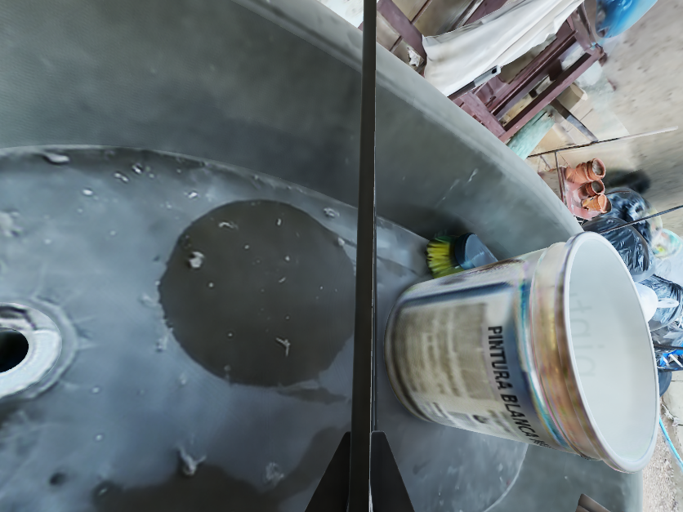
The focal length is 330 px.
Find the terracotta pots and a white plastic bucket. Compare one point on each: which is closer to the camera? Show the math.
Terracotta pots: pixel (585, 169), depth ~ 142.6 cm
White plastic bucket: pixel (555, 347), depth ~ 20.9 cm
Compare the depths: 20.9 < 142.6
Closer: white plastic bucket
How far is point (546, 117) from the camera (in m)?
1.549
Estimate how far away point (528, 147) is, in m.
1.604
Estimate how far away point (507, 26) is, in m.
1.007
